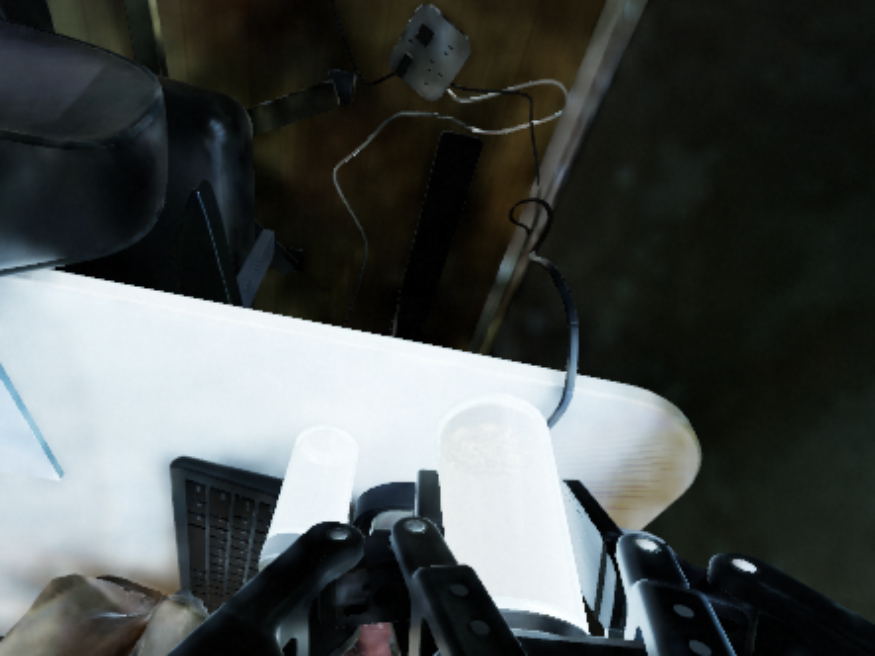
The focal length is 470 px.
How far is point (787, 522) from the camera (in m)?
0.296
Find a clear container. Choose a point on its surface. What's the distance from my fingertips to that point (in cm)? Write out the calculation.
Where the fingertips would meet: pixel (497, 504), depth ≈ 16.1 cm
Clear container: pixel (332, 455), depth ≈ 28.9 cm
Ahead = object depth - fingertip depth = 28.9 - 16.1 = 12.8 cm
Right of the fingertips ≈ -6.8 cm
Down from the fingertips ≈ 1.0 cm
Total distance = sqrt(ahead^2 + right^2 + down^2) = sqrt(12.8^2 + (-6.8)^2 + 1.0^2) = 14.5 cm
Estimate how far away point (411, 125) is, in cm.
86.1
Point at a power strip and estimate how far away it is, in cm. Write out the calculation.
Pixel: (427, 72)
Edge pixels: (403, 33), (457, 72)
Size in pixels = sqrt((457 - 403)^2 + (72 - 33)^2) = 67 px
True size ≈ 10.4 cm
Distance from the camera = focal length * true size / size in pixels = 470 * 10.4 / 67 = 73.0 cm
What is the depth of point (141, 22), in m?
0.716
